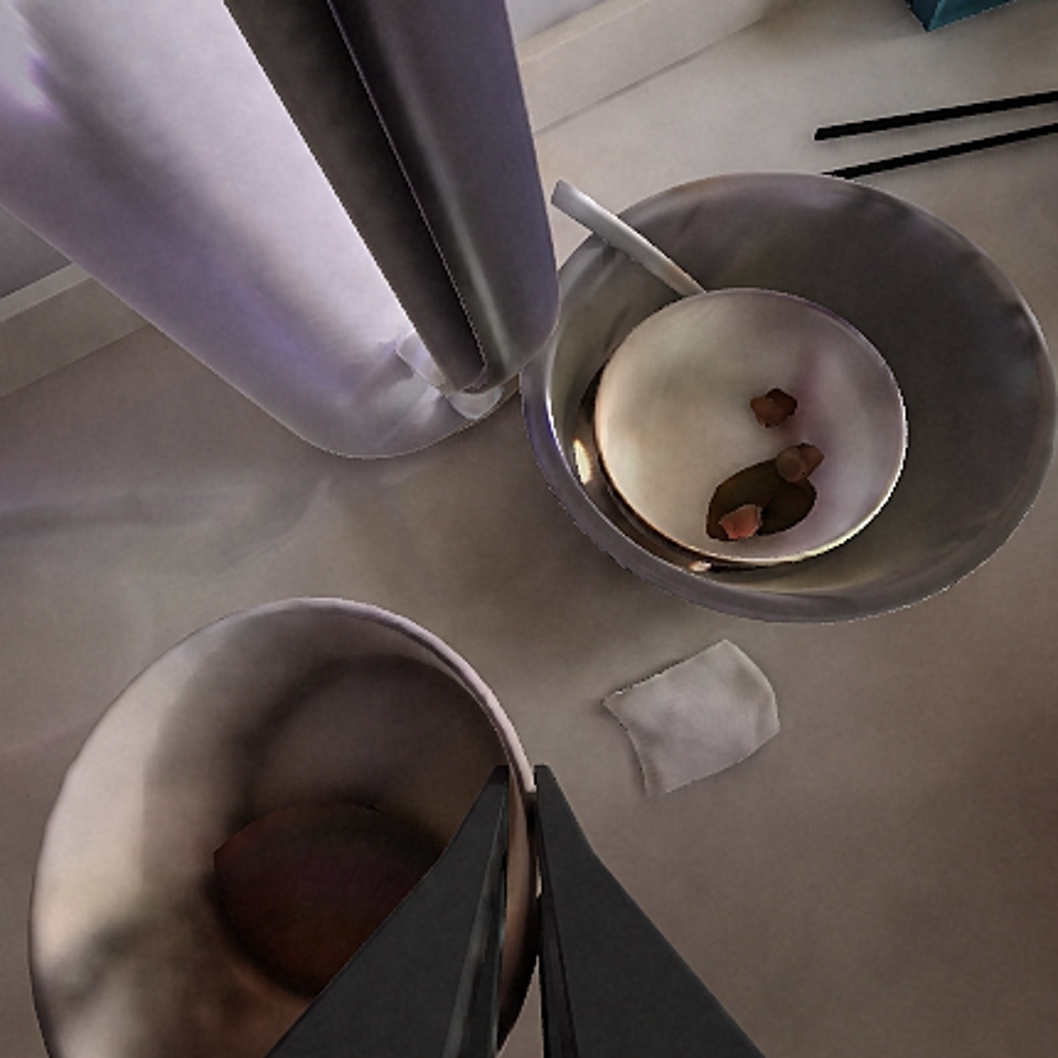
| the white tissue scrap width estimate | 5.3cm |
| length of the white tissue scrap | 7.5cm |
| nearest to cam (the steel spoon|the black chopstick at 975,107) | the steel spoon |
